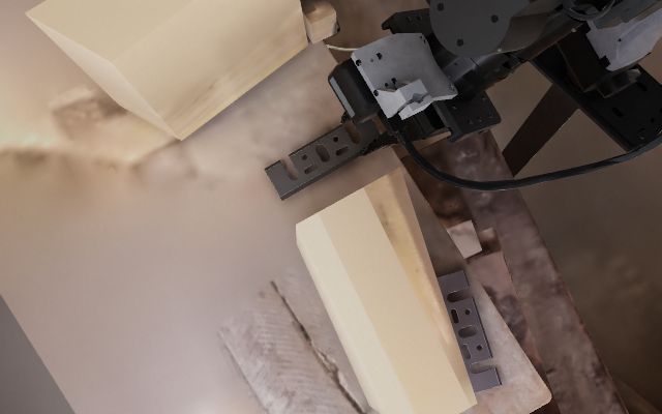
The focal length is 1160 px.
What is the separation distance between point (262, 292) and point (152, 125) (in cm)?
15.9

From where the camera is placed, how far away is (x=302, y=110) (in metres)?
0.920

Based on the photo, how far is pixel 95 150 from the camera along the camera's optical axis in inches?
36.27

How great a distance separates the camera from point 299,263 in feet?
2.973

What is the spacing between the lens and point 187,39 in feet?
2.353

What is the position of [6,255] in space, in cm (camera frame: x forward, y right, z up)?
(91.4, -25.6, -3.8)

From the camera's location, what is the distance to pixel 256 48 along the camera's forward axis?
2.734 ft

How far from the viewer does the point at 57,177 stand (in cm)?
92.0

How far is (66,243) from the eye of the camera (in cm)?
91.3

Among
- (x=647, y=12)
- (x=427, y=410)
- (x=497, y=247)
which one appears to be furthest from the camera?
(x=497, y=247)

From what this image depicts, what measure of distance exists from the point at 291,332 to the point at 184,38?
28.2cm

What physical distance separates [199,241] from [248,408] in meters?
0.135

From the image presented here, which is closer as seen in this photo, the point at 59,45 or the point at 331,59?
the point at 59,45

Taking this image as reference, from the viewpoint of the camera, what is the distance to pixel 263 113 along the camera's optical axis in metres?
0.921

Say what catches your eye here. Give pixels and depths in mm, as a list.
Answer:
- yellow wood block (394, 301): 701 mm
- slotted metal plate (284, 190): 908 mm

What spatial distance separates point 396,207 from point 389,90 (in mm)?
99

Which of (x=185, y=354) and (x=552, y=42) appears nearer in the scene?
(x=552, y=42)

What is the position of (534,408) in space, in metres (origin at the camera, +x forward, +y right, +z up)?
(0.888, 0.156, -0.154)
